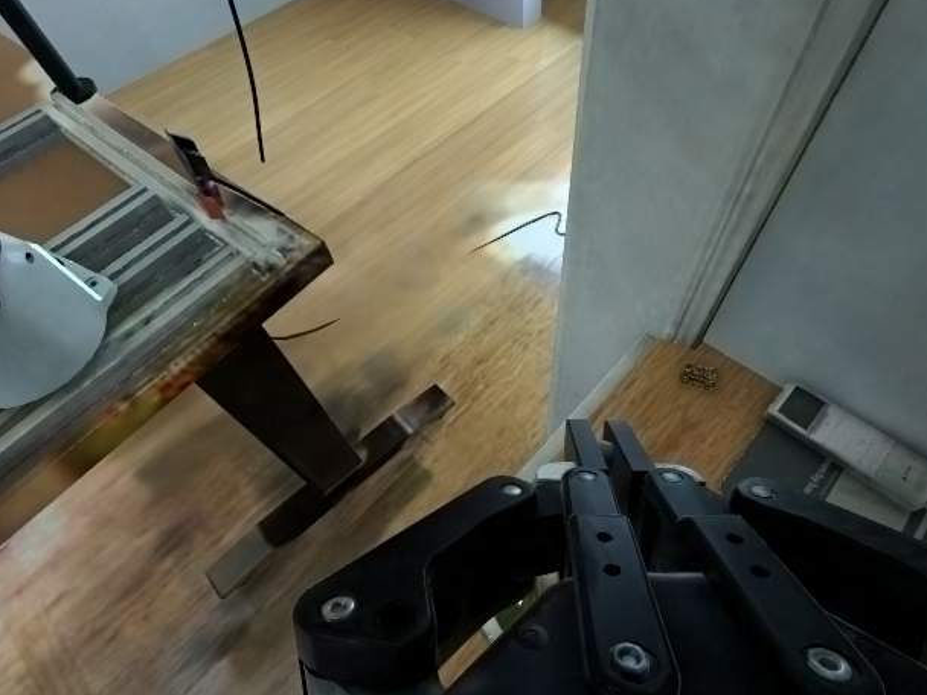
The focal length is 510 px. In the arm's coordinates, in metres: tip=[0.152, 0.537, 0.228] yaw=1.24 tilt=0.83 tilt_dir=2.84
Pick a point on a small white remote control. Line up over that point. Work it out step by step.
Small white remote control: at (921, 490)
Going straight down, the gripper lands at: (561, 544)
Error right in the picture ≈ 0.295 m
Error up in the picture ≈ 0.071 m
Picture right, in the arm's axes = (cos(yaw), sin(yaw)) = (cos(1.24), sin(1.24)) = (0.325, 0.946)
Picture up, in the arm's axes = (-sin(yaw), cos(yaw)) = (-0.946, 0.325)
Move = error right × picture right + error up × picture up = 0.295 × (0.325, 0.946) + 0.071 × (-0.946, 0.325) = (0.029, 0.302) m
Goal = tip + move = (0.152, 0.537) + (0.029, 0.302) = (0.181, 0.839) m
Length of the move = √(0.029² + 0.302²) = 0.303 m
Lined up to begin with (within 0.02 m)? 0.303 ≥ 0.02, so no
